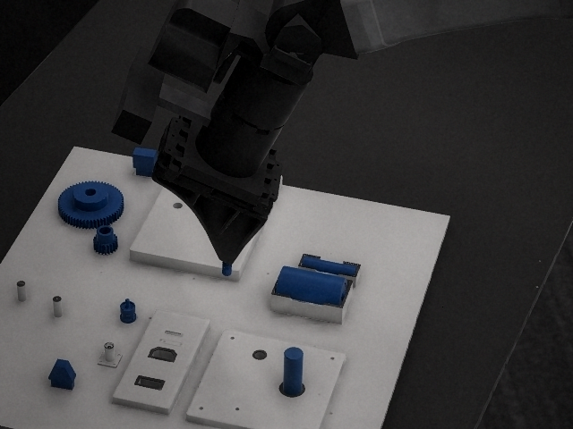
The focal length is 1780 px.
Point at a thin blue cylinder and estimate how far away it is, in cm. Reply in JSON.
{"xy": [329, 269], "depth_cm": 162.4}
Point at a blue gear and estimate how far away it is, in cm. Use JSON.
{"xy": [96, 202], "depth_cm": 168.2}
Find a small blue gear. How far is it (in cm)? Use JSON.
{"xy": [105, 243], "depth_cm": 164.9}
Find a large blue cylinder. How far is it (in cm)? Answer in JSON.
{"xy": [312, 290], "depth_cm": 157.8}
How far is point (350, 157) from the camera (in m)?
1.791
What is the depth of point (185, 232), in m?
1.659
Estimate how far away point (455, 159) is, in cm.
179.2
